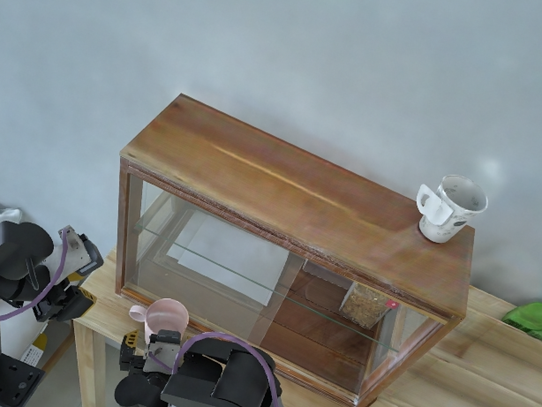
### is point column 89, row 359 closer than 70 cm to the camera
No.

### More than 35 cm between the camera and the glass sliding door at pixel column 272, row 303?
Yes.

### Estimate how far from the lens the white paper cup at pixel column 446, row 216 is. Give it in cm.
72 cm.

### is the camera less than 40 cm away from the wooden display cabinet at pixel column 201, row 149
No.

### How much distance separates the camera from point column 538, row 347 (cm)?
98 cm.

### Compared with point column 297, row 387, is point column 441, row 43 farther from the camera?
No.

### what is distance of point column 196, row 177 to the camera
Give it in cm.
74 cm.

